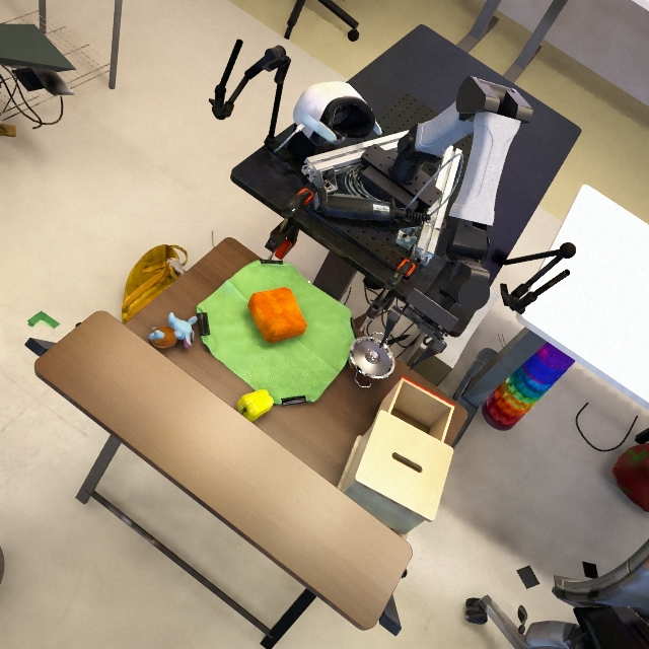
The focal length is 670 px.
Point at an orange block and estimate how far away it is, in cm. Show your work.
Location: (273, 321)
Opposite edges: (266, 291), (287, 338)
Apparent size = √((287 − 266)² + (338 − 291)²) = 51 px
Real size ≈ 10.3 cm
Depth = focal length × real size ÷ apparent size = 670 × 10.3 ÷ 51 = 135.3 cm
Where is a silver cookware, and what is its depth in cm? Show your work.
Location: (365, 349)
Opposite edges: (354, 340), (389, 375)
Apparent size = √((389 − 354)² + (375 − 340)²) = 49 px
Real size ≈ 9.8 cm
Depth = focal length × real size ÷ apparent size = 670 × 9.8 ÷ 49 = 134.0 cm
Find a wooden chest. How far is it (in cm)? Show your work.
Location: (412, 434)
Opposite edges: (363, 435), (444, 481)
Apparent size = √((444 − 363)² + (481 − 435)²) = 93 px
Real size ≈ 16.7 cm
Depth = focal length × real size ÷ apparent size = 670 × 16.7 ÷ 93 = 120.3 cm
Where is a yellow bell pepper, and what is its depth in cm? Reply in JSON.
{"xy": [250, 401], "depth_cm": 117.9}
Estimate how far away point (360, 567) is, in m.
0.99
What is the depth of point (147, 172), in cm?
242.1
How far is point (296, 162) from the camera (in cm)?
152.7
